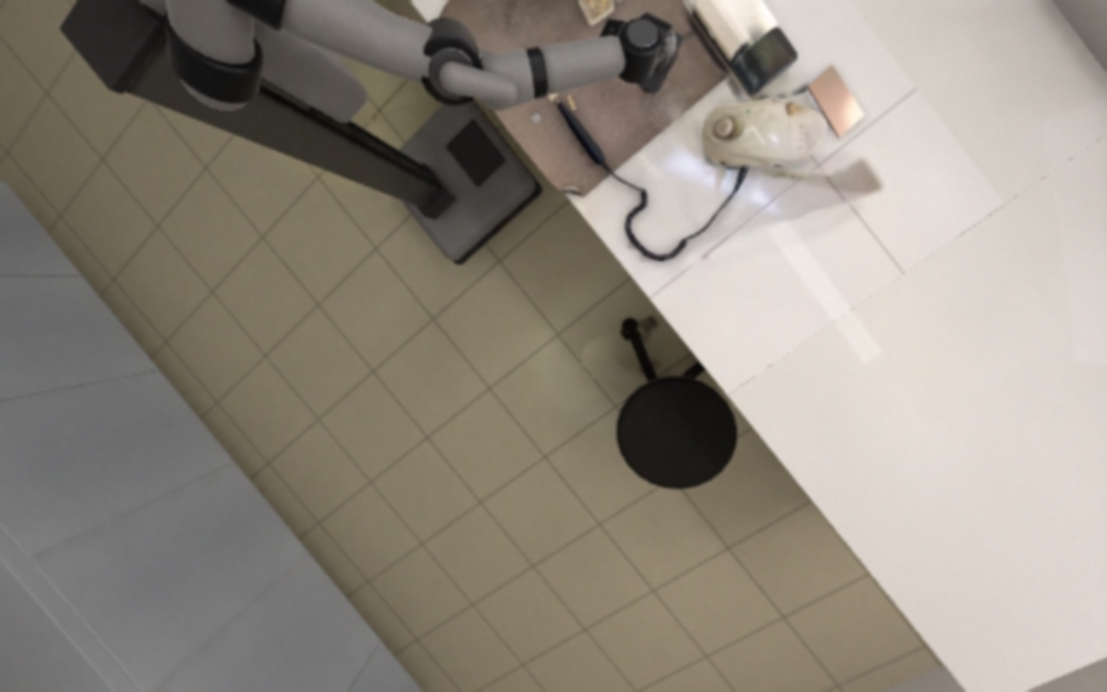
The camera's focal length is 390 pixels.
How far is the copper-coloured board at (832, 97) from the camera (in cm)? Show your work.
Real size: about 11.7 cm
Opposite edges: (819, 76), (851, 126)
Apparent size = sqrt((851 - 819)^2 + (126 - 76)^2) = 59 px
Depth = focal length * real size / apparent size = 390 * 11.7 / 59 = 77.3 cm
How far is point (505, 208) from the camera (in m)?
1.527
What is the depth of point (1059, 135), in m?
0.739
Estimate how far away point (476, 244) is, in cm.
164.3
